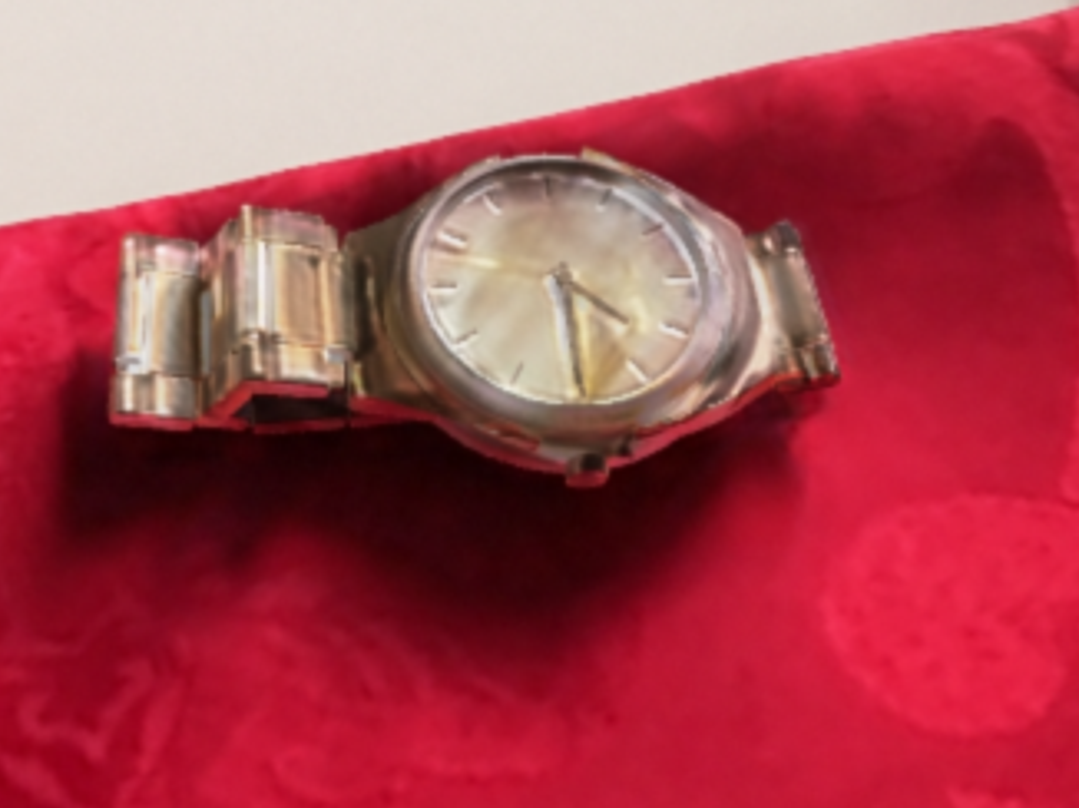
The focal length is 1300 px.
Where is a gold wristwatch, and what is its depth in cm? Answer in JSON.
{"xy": [488, 326], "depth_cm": 14.5}
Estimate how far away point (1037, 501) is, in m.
0.156
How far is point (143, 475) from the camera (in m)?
0.147
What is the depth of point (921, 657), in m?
0.141
